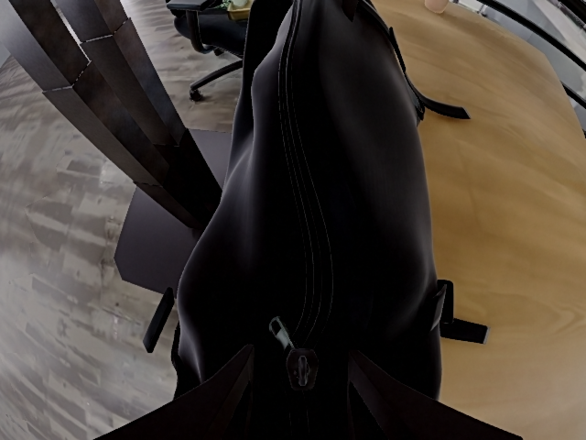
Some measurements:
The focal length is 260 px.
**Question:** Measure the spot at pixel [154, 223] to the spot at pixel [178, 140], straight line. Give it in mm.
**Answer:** approximately 431 millimeters

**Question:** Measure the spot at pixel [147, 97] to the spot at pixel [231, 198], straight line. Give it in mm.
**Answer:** approximately 315 millimeters

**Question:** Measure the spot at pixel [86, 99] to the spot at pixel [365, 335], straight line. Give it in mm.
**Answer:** approximately 365 millimeters

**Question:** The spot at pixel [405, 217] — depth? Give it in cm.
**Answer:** approximately 14 centimeters

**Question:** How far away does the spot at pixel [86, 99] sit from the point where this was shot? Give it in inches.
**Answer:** approximately 9 inches

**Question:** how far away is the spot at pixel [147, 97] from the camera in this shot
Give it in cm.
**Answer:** approximately 36 centimeters

